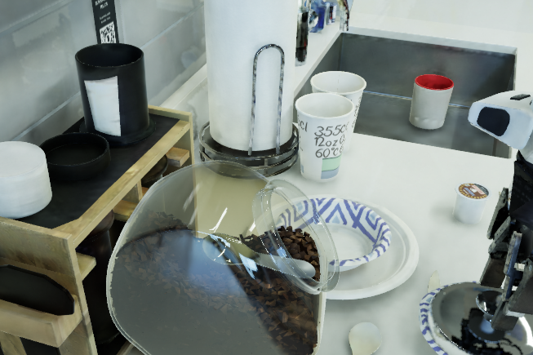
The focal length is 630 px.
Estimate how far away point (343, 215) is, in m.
0.875
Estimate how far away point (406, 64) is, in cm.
158.4
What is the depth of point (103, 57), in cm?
67.3
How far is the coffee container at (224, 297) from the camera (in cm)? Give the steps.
Real size ≈ 20.9 cm
Edge pixels: (116, 244), (325, 304)
Apparent size = sqrt((325 - 116)^2 + (304 - 244)^2) = 217 px
Depth = focal length * real size / apparent size = 630 * 20.9 / 217 = 60.7 cm
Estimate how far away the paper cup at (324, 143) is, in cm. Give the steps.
Real size ≈ 13.6 cm
Edge pixels: (324, 93), (324, 181)
Apparent size = 181 - 93 = 88 px
Depth = focal length * real size / apparent size = 630 * 13.6 / 88 = 97.4 cm
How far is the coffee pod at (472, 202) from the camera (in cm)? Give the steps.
Real size ≈ 6.1 cm
Edge pixels: (470, 224), (474, 182)
Apparent size = sqrt((474 - 470)^2 + (224 - 182)^2) = 42 px
Depth = focal length * real size / apparent size = 630 * 6.1 / 42 = 91.5 cm
